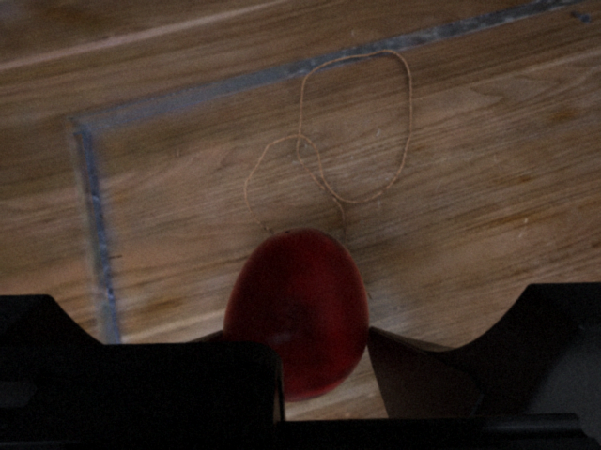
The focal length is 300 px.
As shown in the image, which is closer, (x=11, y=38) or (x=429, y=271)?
(x=429, y=271)

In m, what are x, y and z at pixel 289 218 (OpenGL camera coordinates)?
(-0.011, 0.007, -0.316)

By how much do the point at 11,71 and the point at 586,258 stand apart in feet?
2.212

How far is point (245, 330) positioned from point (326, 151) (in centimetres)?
24.6

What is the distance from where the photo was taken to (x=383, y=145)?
0.333 meters

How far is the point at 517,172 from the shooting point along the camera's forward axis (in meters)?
0.327

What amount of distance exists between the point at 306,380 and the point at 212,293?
0.198m

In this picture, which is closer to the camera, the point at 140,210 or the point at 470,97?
the point at 140,210

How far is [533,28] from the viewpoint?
0.363m

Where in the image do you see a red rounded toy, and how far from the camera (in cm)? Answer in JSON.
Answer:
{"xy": [314, 311], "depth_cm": 12.8}

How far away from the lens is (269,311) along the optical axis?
12.7 cm

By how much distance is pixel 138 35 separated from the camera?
36.1 cm

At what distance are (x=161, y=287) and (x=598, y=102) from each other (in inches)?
20.83

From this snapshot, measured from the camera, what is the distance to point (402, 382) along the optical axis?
0.357 ft

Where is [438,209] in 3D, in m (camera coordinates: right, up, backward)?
(0.147, 0.017, -0.318)

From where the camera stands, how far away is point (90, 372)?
0.038 metres

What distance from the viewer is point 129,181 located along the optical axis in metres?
0.325

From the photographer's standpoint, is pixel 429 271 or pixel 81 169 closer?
pixel 429 271
